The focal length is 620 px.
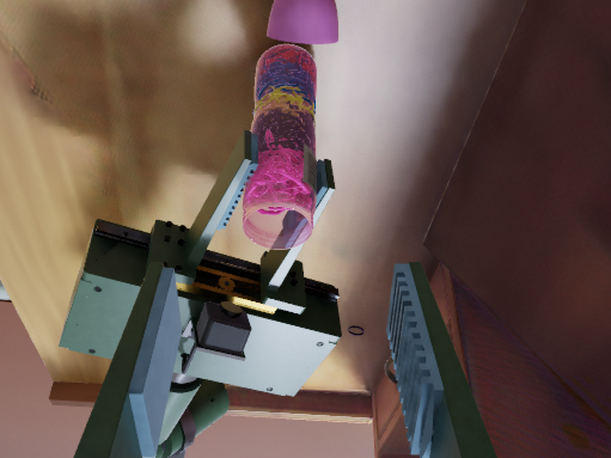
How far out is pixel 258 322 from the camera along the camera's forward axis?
35.7cm

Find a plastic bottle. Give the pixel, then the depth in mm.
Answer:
(298, 146), 305 mm

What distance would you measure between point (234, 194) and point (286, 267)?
5.8 cm

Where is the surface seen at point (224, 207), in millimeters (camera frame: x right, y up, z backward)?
(-41, 11, -309)

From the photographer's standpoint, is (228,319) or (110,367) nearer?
(110,367)

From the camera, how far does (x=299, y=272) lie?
37.5 cm

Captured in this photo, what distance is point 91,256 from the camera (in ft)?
1.08

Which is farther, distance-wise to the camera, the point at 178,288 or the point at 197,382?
the point at 197,382

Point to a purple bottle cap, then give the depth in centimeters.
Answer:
(305, 10), 31.0 centimeters

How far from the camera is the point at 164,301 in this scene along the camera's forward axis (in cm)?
15.5

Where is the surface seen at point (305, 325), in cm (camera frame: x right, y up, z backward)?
(0.0, -5.7, -36.5)

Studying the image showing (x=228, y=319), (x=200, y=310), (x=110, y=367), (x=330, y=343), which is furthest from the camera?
(x=330, y=343)

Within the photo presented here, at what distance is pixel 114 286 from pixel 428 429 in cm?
23.3

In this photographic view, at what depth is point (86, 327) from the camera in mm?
350

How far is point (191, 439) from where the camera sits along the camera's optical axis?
0.50 meters

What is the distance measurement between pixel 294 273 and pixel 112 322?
108 mm

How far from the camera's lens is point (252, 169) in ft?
0.97

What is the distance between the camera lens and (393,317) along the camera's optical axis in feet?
0.56
